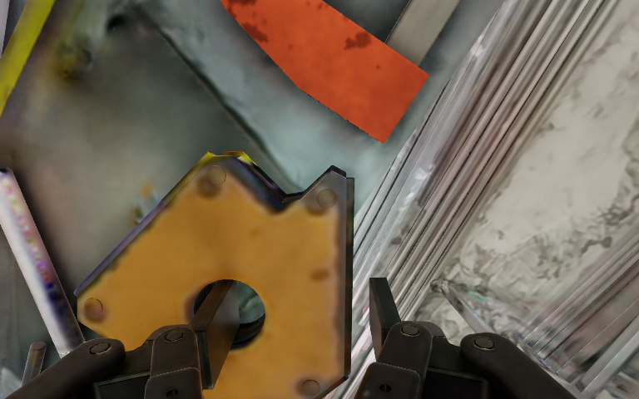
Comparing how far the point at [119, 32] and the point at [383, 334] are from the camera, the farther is the point at [119, 32].
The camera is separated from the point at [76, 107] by 16 centimeters.
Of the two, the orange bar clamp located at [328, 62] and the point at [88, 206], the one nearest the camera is the orange bar clamp located at [328, 62].
